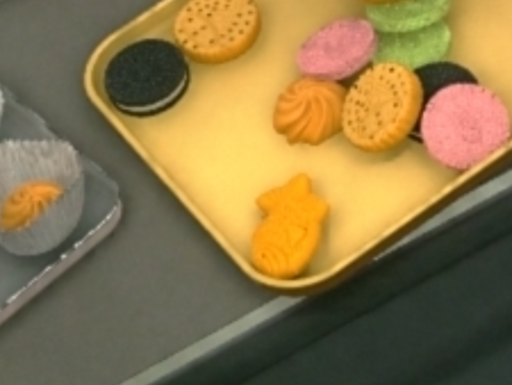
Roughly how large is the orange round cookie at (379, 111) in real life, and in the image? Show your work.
Actual size ≈ 4.8 cm
Edge pixels: (360, 149), (402, 66)
Size in the image = √((402 - 360)² + (149 - 66)²) = 93 px
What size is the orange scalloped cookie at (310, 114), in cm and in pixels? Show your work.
Actual size ≈ 3.6 cm
Edge pixels: (310, 77), (310, 145)
Size in the image = 145 - 77 = 68 px
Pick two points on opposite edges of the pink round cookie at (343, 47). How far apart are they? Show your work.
Actual size ≈ 4.5 cm
Edge pixels: (300, 69), (375, 32)
Size in the image = √((375 - 300)² + (69 - 32)²) = 84 px
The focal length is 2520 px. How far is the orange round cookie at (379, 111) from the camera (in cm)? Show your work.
Distance from the camera = focal length × actual size / size in the image = 2520 × 4.8 / 93 = 130.1 cm
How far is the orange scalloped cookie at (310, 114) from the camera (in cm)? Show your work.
Distance from the camera = focal length × actual size / size in the image = 2520 × 3.6 / 68 = 133.4 cm
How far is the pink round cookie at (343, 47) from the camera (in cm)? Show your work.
Distance from the camera = focal length × actual size / size in the image = 2520 × 4.5 / 84 = 135.0 cm
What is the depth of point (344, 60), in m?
1.33
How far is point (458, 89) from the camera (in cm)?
128.6
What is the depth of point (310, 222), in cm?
126.2
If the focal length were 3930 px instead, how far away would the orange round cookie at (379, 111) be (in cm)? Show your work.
Distance from the camera = focal length × actual size / size in the image = 3930 × 4.8 / 93 = 202.8 cm
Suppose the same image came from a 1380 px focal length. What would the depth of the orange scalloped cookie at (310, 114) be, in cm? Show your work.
Distance from the camera = focal length × actual size / size in the image = 1380 × 3.6 / 68 = 73.1 cm
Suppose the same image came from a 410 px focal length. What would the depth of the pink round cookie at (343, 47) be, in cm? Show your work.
Distance from the camera = focal length × actual size / size in the image = 410 × 4.5 / 84 = 22.0 cm
